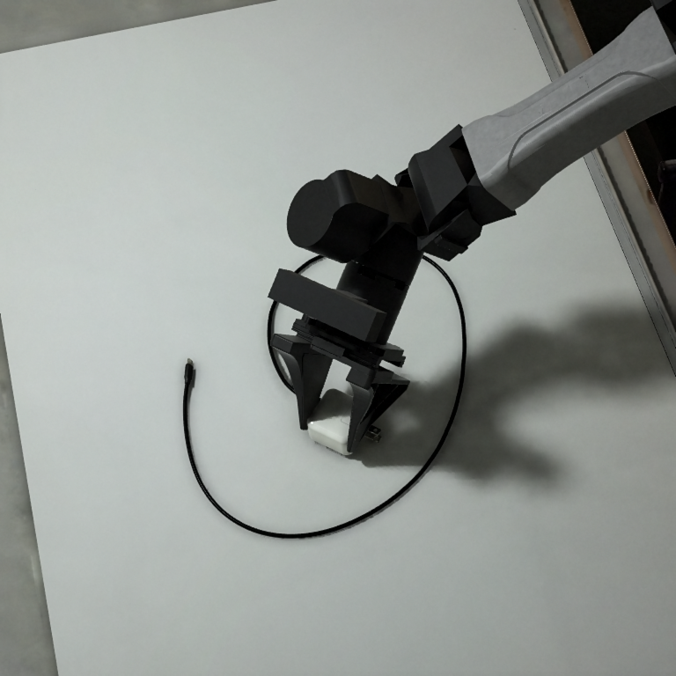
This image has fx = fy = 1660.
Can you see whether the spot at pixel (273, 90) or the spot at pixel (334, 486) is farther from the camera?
The spot at pixel (273, 90)
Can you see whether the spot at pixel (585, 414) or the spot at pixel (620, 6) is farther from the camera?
The spot at pixel (620, 6)
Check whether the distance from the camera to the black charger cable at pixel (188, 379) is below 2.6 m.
Yes
